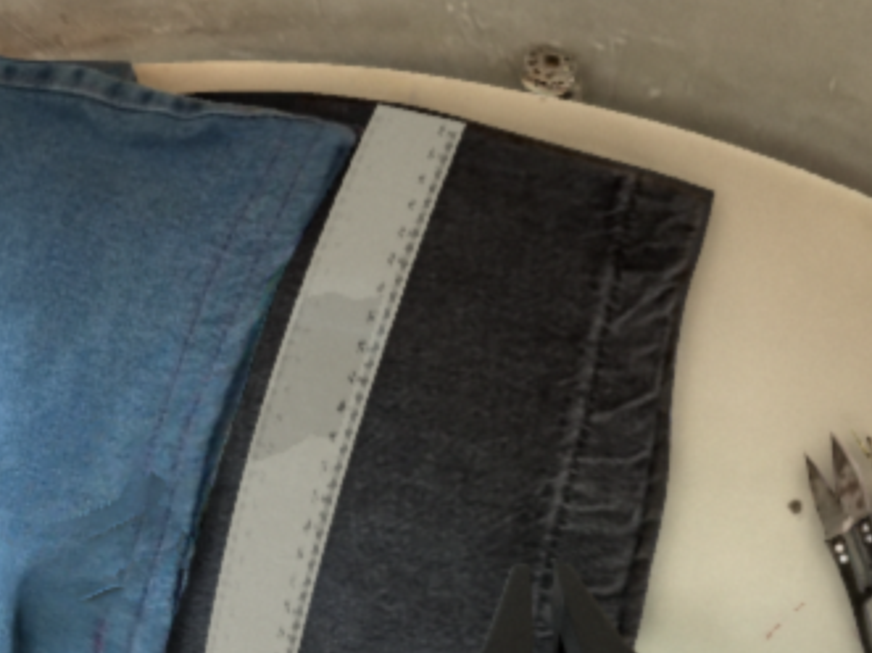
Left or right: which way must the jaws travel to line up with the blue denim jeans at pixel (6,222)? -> Left
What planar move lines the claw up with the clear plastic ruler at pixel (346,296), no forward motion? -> 5.8 cm left and 3.8 cm up
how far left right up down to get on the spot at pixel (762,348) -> 8.4 cm right and 2.0 cm up
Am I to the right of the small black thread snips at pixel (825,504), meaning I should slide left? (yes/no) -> No
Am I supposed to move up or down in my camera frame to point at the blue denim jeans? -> Up
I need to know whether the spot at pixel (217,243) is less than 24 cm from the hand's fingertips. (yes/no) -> Yes
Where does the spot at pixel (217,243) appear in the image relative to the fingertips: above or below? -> Above
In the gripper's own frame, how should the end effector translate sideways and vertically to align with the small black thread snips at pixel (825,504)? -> 10.8 cm right and 2.5 cm down
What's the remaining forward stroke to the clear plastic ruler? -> Around 8.4 cm
